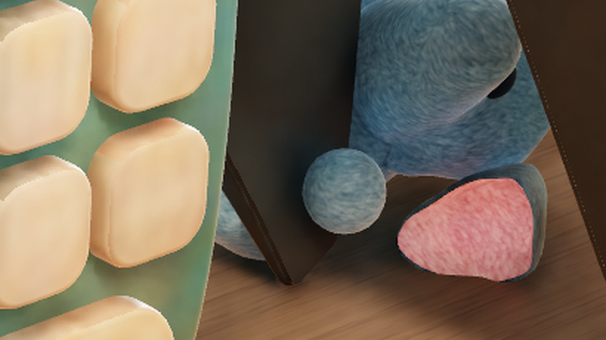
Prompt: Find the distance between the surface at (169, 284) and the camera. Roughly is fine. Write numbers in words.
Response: forty-eight centimetres

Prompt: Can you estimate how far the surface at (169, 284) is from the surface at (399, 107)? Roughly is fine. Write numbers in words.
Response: eight centimetres

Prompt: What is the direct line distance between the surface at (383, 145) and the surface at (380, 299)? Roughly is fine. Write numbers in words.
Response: three centimetres

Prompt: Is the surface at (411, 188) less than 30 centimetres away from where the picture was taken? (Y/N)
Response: N

